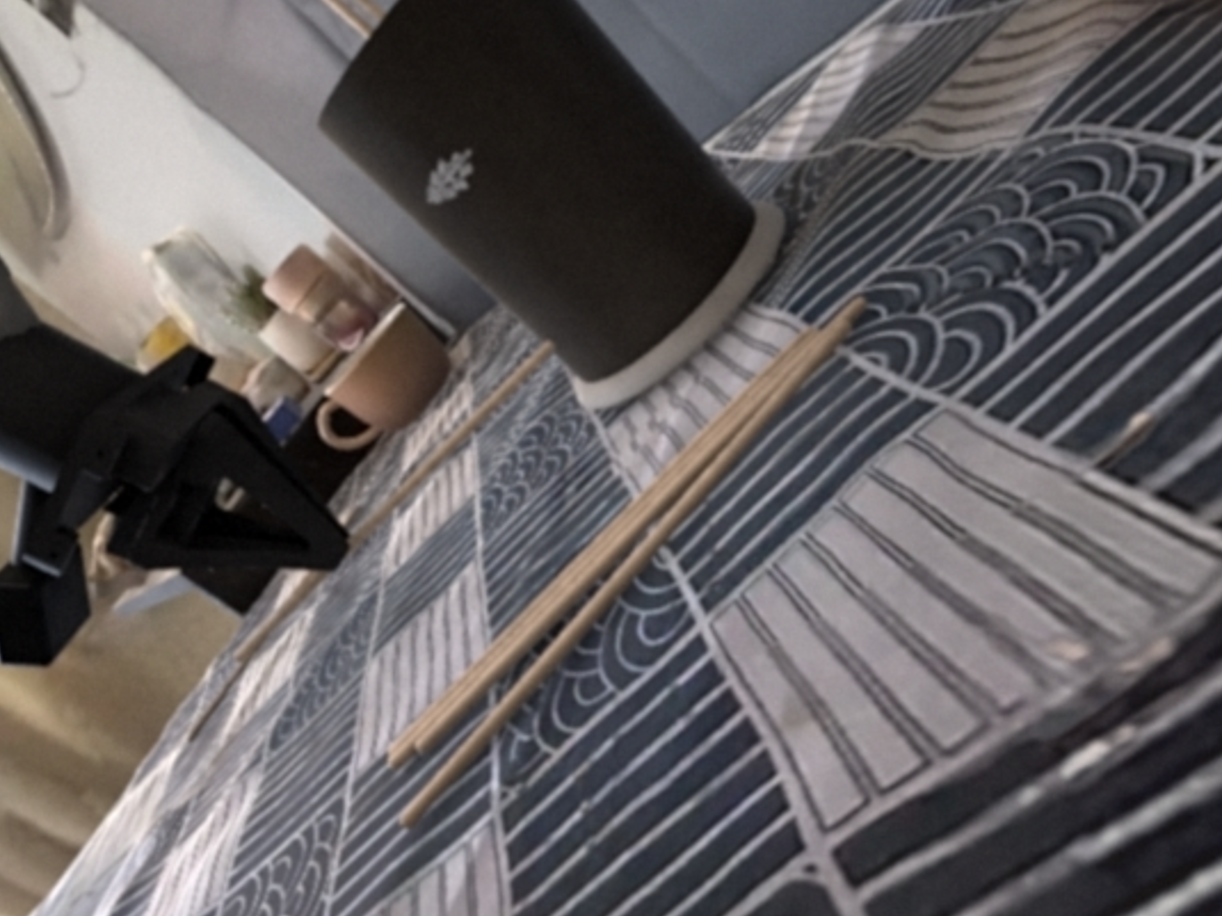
the black cylindrical container at [556, 113] measured length (inches):
6.4
farther object (the pink cylindrical container at [318, 284] | the black cylindrical container at [556, 113]):
pink cylindrical container
object width the black cylindrical container at [556, 113] (inches):
4.0
